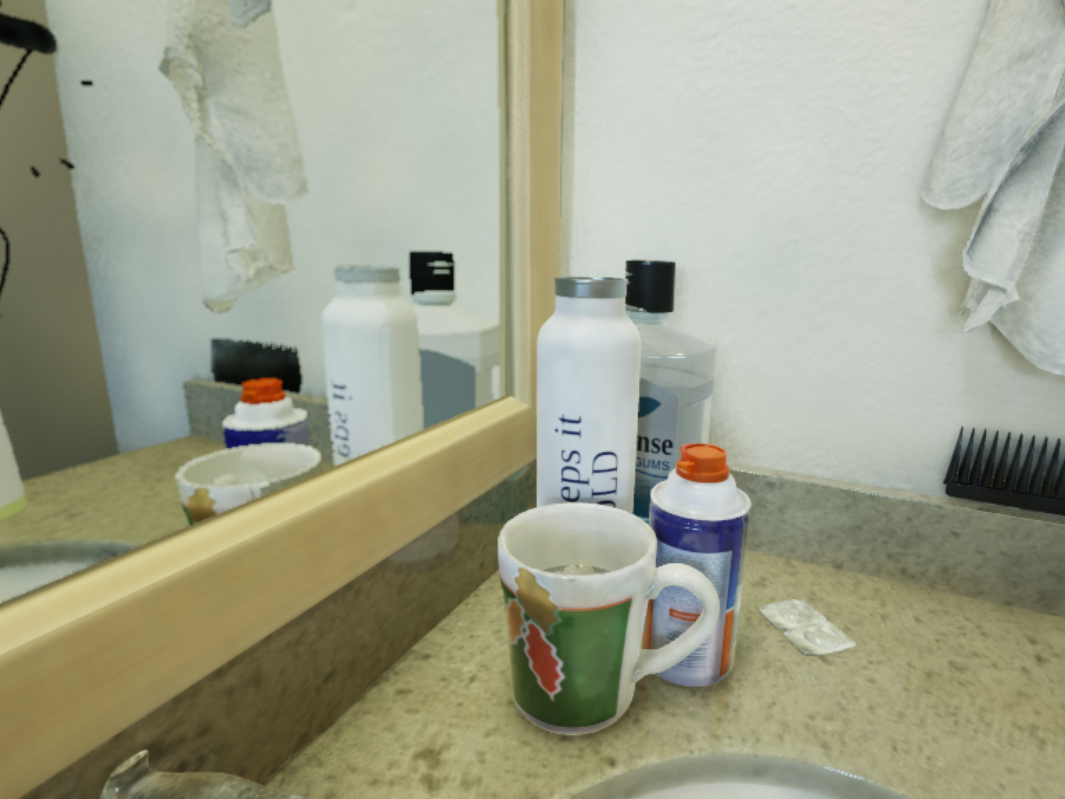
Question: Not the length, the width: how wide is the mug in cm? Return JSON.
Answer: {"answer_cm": 12.1}

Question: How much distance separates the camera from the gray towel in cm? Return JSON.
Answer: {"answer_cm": 40.8}

